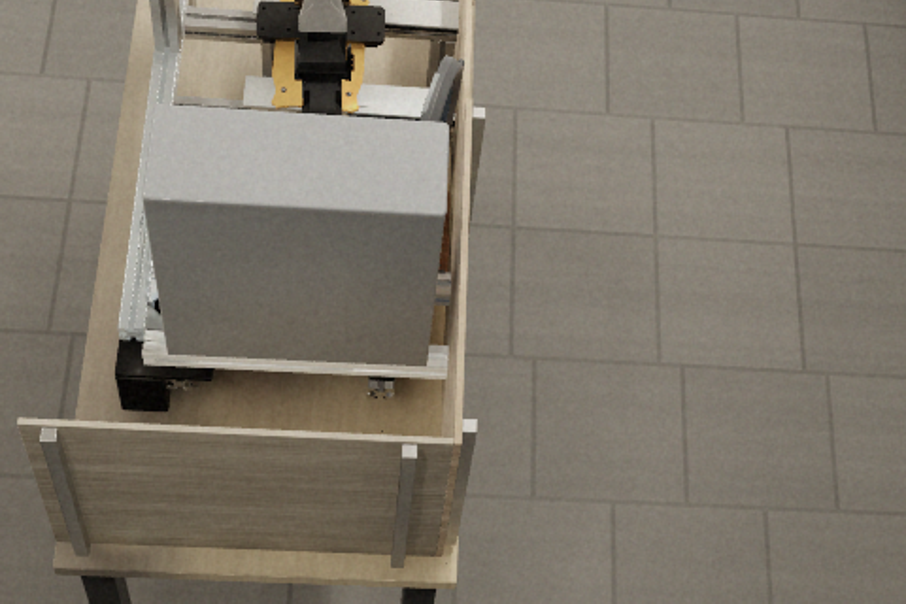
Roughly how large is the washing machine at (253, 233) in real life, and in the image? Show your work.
True size: about 37.4 cm
Edges: (147, 228), (441, 242)
Size in the image = sqrt((441 - 147)^2 + (242 - 228)^2) = 294 px
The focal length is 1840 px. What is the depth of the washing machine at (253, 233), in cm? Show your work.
Depth = focal length * true size / size in the image = 1840 * 37.4 / 294 = 234.1 cm
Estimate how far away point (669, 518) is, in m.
3.605
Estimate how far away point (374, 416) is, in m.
2.832
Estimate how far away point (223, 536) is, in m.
2.653
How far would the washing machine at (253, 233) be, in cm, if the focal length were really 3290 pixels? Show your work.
Depth = focal length * true size / size in the image = 3290 * 37.4 / 294 = 418.5 cm
